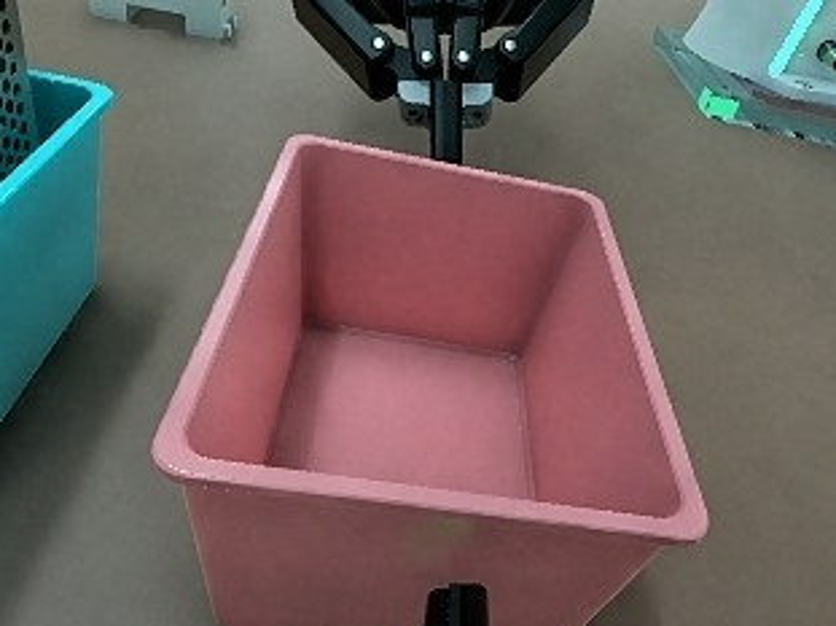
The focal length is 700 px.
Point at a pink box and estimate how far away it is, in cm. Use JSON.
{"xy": [412, 334], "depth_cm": 27.3}
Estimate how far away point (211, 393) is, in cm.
14.5
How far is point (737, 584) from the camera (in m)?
0.223
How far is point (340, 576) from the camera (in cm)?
15.3
